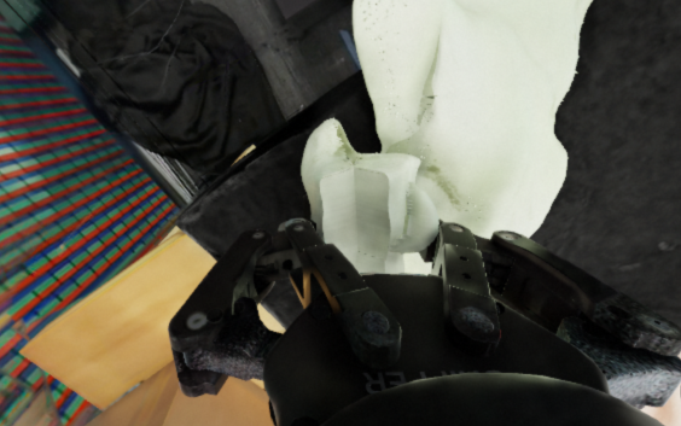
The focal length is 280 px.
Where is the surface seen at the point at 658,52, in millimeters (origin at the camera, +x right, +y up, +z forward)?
(189, 100, 196)

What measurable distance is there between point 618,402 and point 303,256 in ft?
0.243

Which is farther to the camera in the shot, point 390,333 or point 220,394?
point 220,394

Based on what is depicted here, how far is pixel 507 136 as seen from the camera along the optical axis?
0.502ft

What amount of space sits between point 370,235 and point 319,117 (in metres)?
0.097

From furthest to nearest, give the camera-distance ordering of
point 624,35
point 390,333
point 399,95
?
point 624,35 → point 399,95 → point 390,333

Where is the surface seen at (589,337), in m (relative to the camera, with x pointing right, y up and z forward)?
(0.068, -0.034, 0.095)

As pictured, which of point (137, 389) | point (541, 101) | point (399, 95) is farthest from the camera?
point (137, 389)

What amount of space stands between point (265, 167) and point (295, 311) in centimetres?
13.8

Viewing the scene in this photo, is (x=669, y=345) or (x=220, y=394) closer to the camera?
(x=669, y=345)

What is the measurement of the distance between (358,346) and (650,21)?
257 mm

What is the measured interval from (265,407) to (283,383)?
28.9 cm

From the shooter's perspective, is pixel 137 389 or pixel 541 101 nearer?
pixel 541 101

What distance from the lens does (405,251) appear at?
0.137 meters

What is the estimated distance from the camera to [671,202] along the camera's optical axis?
249mm

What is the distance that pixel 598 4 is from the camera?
0.179m

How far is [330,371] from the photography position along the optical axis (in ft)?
0.240

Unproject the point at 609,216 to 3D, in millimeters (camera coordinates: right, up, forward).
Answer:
(197, 0, 250)

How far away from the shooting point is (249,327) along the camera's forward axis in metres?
0.082

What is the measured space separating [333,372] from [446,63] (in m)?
0.133

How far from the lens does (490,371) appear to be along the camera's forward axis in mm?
76

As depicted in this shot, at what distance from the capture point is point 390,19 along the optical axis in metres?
0.110

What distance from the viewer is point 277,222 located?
0.217 meters
